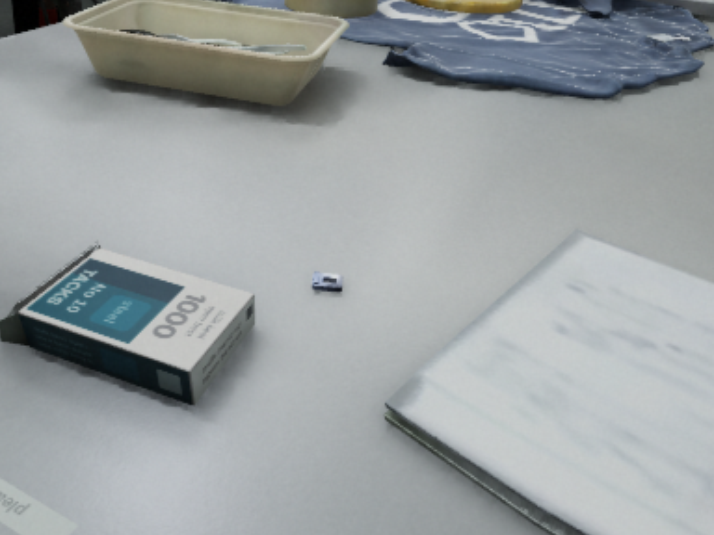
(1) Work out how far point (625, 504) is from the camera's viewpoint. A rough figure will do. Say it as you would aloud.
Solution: Thirty centimetres
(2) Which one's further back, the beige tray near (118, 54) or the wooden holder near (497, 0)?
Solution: The wooden holder
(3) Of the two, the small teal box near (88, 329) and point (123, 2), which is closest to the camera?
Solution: The small teal box near (88, 329)
